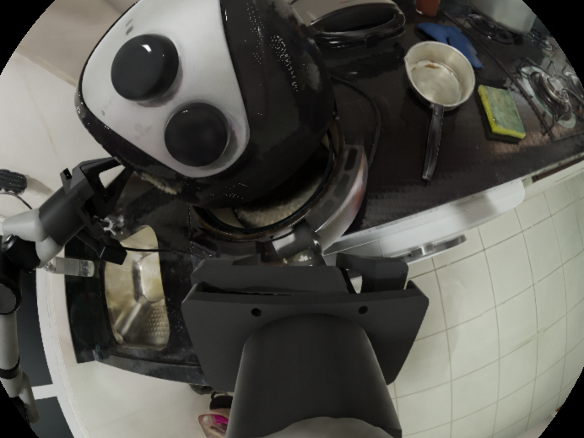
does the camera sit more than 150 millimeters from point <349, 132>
Yes.
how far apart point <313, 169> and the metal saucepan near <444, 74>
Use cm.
32 centimeters.
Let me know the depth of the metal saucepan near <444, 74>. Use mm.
291 millimeters.
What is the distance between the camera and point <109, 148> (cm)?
13 centimeters.
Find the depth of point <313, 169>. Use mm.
334 millimeters.
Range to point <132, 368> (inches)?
16 inches.
